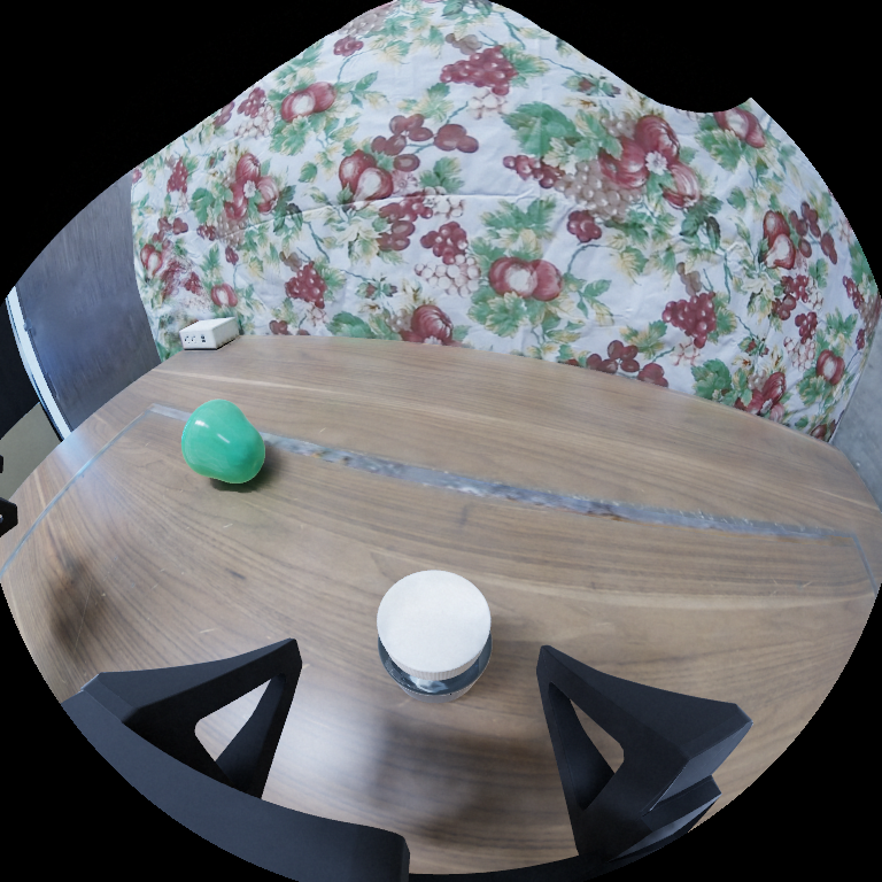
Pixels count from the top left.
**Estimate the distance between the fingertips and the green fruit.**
20.6 centimetres.

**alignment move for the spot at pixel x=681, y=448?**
Right 27.5 centimetres and up 6.1 centimetres.

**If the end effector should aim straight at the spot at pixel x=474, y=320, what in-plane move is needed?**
Right 5.8 centimetres and up 23.2 centimetres.

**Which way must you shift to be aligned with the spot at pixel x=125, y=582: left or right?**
Left.

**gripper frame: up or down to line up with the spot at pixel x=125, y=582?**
Down.

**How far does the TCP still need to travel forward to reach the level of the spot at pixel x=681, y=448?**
19.2 centimetres.

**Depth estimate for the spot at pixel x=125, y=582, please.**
14.8 centimetres.

